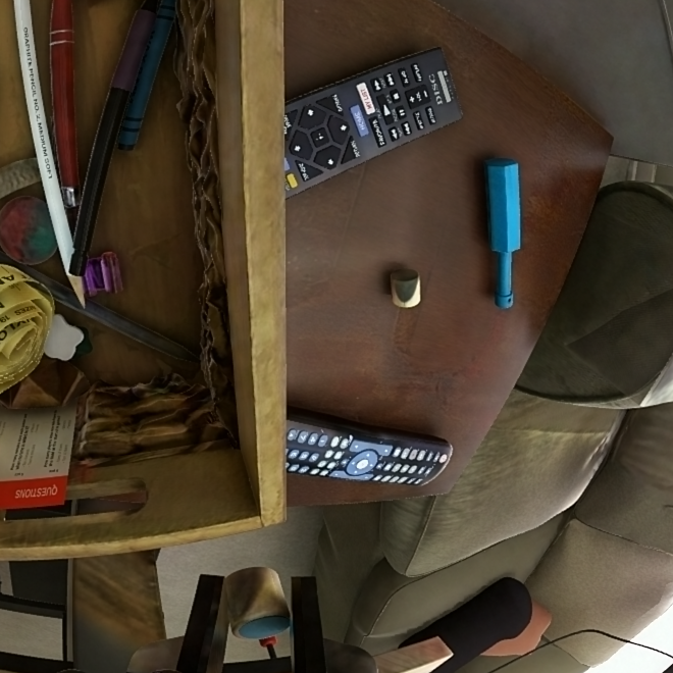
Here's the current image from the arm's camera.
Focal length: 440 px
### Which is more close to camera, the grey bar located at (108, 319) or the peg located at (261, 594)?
the peg

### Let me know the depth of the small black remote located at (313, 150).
204 millimetres

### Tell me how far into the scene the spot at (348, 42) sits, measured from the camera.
199 millimetres

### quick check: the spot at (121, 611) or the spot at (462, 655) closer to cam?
the spot at (121, 611)

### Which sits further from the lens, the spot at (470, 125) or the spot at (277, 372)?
the spot at (470, 125)

